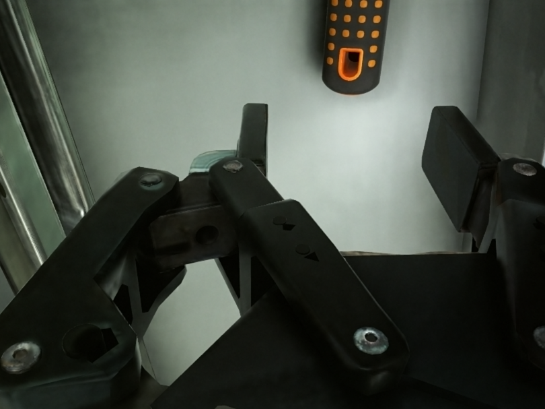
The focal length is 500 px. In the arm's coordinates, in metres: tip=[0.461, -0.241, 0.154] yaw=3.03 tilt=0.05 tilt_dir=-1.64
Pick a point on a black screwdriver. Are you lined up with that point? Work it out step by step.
Black screwdriver: at (371, 19)
Spot straight below the gripper: (313, 48)
Offset right in the picture ≈ 0.021 m
Offset up in the picture ≈ 0.019 m
Picture right, in the arm's axes = (cos(yaw), sin(yaw)) = (cos(3.03), sin(3.03)) = (-0.994, 0.111)
Picture up, in the arm's axes = (-sin(yaw), cos(yaw)) = (-0.111, -0.994)
Move = offset right × picture right + offset up × picture up = 0.021 × (-0.994, 0.111) + 0.019 × (-0.111, -0.994) = (-0.023, -0.017) m
Target = tip + move = (0.461, -0.241) + (-0.023, -0.017) = (0.438, -0.258) m
Length of the move = √((-0.023)² + (-0.017)²) = 0.029 m
Lined up (within 0.02 m)? 0.029 ≥ 0.02, so no
